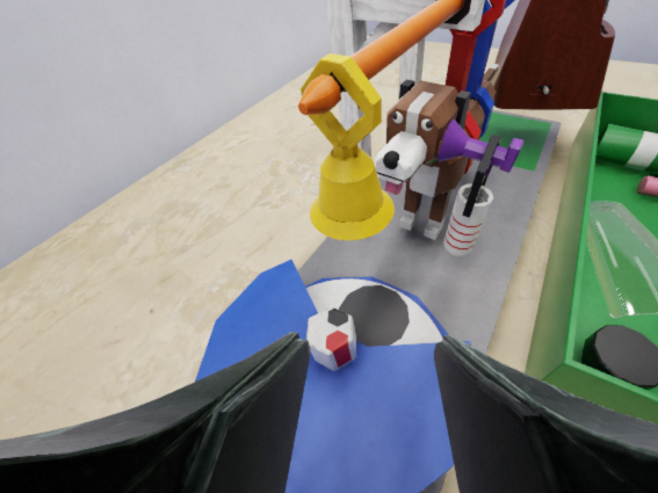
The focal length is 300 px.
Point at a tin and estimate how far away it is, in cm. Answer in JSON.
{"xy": [648, 158], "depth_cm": 34.3}
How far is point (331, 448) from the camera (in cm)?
15.8
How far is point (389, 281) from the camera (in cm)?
27.3
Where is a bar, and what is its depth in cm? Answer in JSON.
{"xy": [385, 53], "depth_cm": 11.0}
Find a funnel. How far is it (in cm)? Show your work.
Position in the image: (456, 147)
Edges: (443, 138), (482, 155)
Apparent size = √((482 - 443)² + (155 - 138)²) = 43 px
True size ≈ 2.4 cm
Depth = focal length · true size / apparent size = 300 · 2.4 / 43 = 16.7 cm
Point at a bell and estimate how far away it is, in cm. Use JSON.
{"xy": [349, 174], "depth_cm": 11.6}
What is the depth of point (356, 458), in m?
0.154
